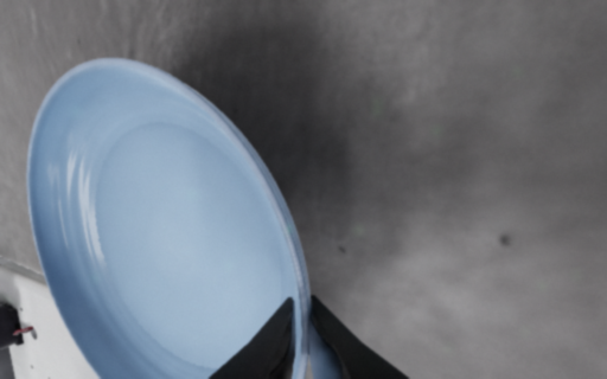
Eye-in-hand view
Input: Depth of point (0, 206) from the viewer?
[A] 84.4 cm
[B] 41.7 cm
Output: B
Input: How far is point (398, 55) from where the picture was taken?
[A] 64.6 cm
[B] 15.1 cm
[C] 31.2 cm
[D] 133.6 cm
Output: B
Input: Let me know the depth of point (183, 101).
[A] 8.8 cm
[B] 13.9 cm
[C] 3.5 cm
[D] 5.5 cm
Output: B
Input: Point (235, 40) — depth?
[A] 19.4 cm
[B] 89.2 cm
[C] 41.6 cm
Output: A
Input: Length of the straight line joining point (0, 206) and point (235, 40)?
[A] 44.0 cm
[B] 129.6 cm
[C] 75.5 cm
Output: A
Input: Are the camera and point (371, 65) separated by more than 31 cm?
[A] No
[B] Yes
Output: A
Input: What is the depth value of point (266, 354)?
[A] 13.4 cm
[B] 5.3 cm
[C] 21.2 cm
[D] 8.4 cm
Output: D
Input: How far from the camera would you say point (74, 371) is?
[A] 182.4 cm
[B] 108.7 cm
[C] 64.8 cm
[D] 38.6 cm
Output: D
